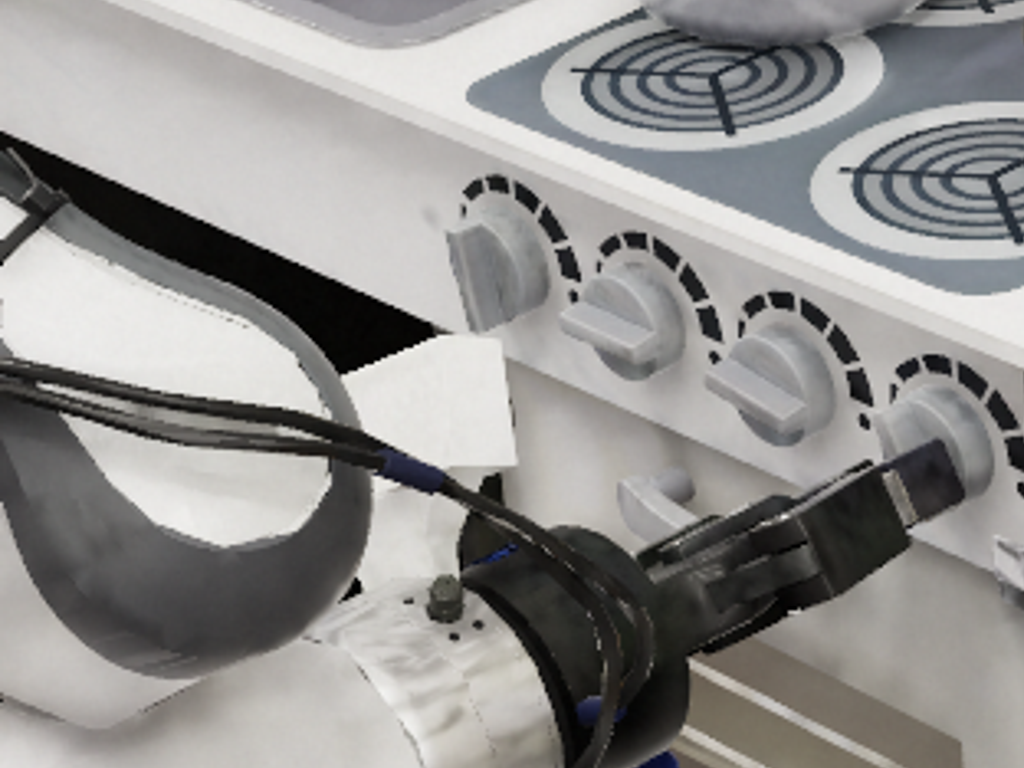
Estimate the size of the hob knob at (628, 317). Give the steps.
Physical size: about 4.0 cm
Edge pixels: (587, 284), (679, 359)
Size in the image = sqrt((679 - 587)^2 + (359 - 284)^2) = 119 px
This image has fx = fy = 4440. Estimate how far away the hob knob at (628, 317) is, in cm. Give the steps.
Distance = focal length * physical size / size in the image = 4440 * 4.0 / 119 = 149.2 cm
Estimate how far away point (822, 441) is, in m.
1.460
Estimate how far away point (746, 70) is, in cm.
153.2
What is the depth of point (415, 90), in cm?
153.8
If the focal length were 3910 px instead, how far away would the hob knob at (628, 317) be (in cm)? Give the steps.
Distance = focal length * physical size / size in the image = 3910 * 4.0 / 119 = 131.4 cm
